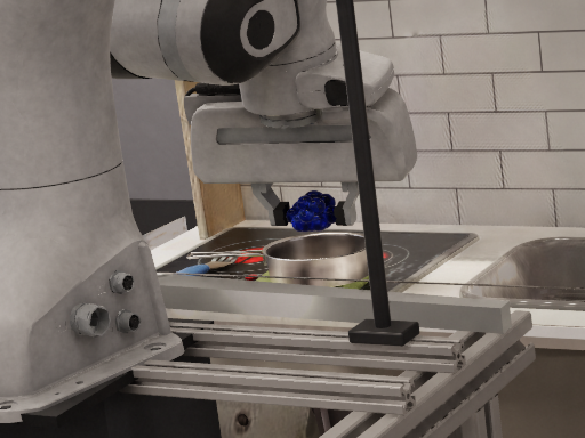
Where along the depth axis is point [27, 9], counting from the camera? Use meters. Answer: Depth: 1.31 m.
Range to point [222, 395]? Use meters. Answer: I'd say 1.33 m.
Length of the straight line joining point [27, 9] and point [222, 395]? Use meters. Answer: I get 0.30 m.
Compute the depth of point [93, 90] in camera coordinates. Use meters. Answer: About 1.37 m.
